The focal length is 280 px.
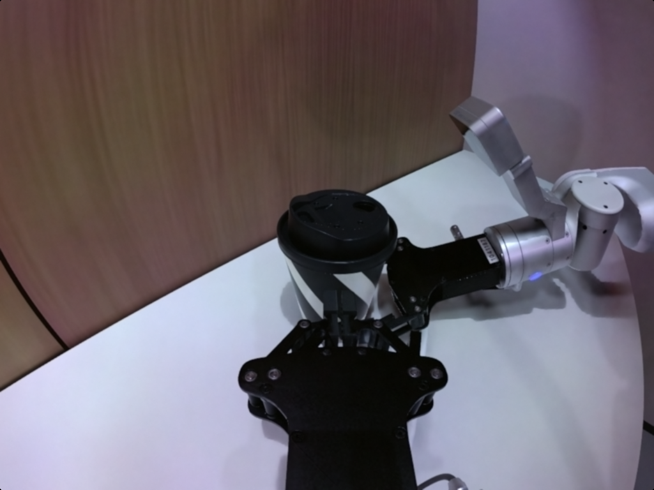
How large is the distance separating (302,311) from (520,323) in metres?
0.23

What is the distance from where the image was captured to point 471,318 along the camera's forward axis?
25.2 cm

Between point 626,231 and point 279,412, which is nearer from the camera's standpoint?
point 279,412

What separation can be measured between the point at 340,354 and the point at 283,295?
0.17m

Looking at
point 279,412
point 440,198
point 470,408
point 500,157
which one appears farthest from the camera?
point 440,198

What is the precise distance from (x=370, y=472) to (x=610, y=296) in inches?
17.34

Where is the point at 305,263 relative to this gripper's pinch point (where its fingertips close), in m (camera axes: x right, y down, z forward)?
(-0.021, -0.022, 0.005)

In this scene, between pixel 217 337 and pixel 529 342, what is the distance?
0.30m

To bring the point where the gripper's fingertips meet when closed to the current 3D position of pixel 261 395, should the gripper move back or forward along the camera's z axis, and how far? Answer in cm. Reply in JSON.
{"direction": "back", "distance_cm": 7.4}

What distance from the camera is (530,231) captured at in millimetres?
193

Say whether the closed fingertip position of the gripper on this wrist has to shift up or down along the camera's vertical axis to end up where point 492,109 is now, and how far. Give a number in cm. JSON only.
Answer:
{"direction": "up", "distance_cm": 11.0}

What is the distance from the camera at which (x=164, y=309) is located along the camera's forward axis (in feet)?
0.83

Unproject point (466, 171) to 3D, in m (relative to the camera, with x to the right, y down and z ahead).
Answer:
(0.338, -0.177, 0.608)

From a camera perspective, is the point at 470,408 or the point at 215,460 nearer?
the point at 215,460

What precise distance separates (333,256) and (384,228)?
39 millimetres

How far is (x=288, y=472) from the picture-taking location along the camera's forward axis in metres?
0.07

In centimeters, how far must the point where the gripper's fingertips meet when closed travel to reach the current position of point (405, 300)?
6.9

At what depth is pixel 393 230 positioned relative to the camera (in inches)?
8.01

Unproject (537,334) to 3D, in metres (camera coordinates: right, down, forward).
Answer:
(0.220, 0.093, 0.226)

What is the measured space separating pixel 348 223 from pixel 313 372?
10.5 cm

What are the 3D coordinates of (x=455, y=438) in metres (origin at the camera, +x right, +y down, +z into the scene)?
(0.093, 0.141, 0.156)

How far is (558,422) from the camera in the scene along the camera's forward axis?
14.6cm

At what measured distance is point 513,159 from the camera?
0.14 metres

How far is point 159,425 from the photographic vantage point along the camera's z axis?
0.513 ft

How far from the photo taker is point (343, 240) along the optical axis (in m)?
0.17

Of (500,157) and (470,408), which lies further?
(470,408)

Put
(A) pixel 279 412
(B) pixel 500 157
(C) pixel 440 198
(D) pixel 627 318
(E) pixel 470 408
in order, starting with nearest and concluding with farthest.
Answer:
(A) pixel 279 412 < (B) pixel 500 157 < (E) pixel 470 408 < (D) pixel 627 318 < (C) pixel 440 198
